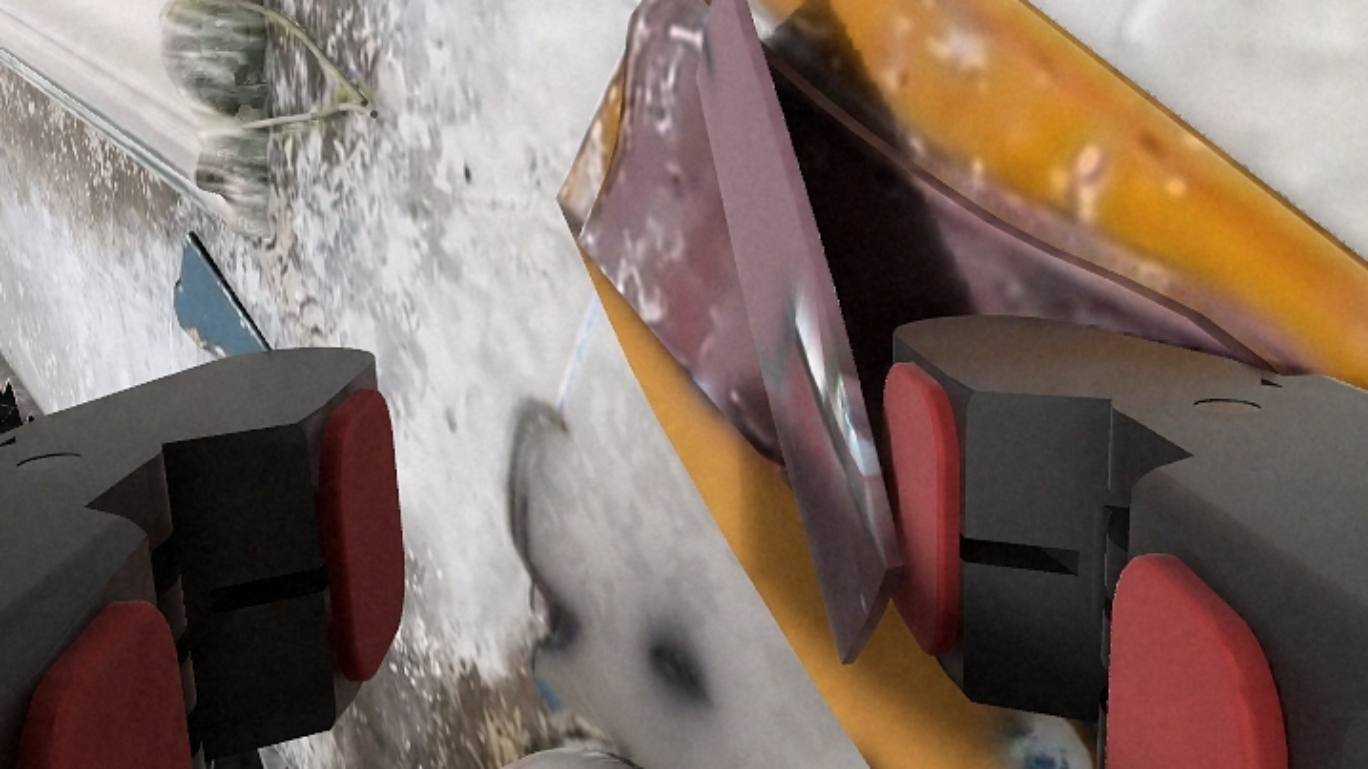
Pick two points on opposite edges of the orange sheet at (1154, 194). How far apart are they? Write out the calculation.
Actual size ≈ 2.3 cm
Edge pixels: (1101, 265), (1201, 134)
Size in pixels = √((1201 − 1101)² + (265 − 134)²) = 165 px
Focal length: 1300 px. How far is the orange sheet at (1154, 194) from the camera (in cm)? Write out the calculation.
Depth = focal length × actual size ÷ size in pixels = 1300 × 2.3 ÷ 165 = 18.1 cm
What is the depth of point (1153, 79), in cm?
17.8
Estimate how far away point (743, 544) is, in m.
0.27
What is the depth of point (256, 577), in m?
0.15
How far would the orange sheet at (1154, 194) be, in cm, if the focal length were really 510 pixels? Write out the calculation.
Depth = focal length × actual size ÷ size in pixels = 510 × 2.3 ÷ 165 = 7.1 cm
